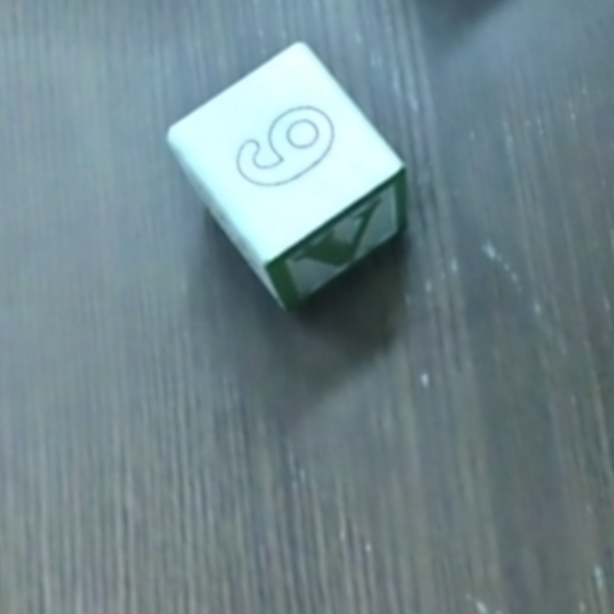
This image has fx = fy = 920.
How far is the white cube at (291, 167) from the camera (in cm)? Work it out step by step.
Actual span ≈ 4.1 cm
Edges: (233, 85), (360, 263)
Span in the image = √((360 - 233)² + (263 - 85)²) = 219 px
Depth = focal length × actual span / span in the image = 920 × 4.1 / 219 = 17.2 cm
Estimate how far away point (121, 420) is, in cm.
17.8
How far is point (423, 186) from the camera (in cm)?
18.8
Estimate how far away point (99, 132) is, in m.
0.19
